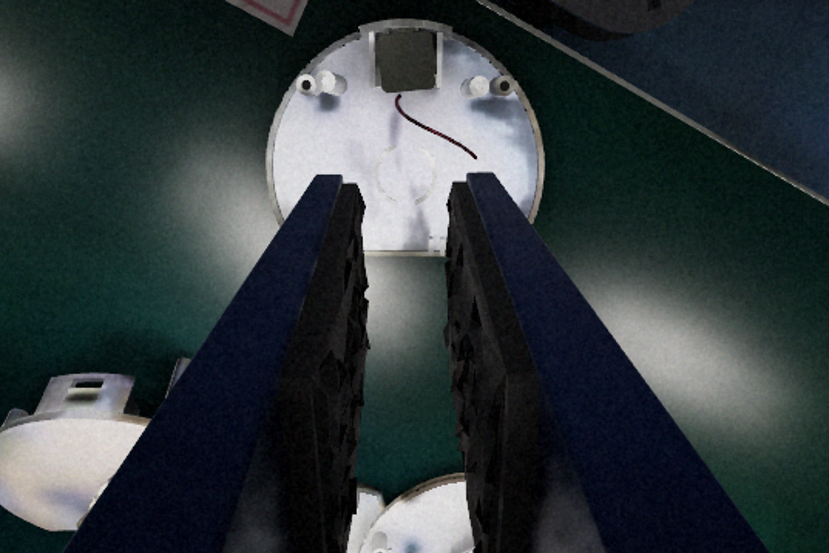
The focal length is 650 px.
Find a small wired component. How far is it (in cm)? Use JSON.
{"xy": [414, 65], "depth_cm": 17.8}
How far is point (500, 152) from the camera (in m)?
0.20
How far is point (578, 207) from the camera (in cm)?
20.6
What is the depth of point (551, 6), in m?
0.65
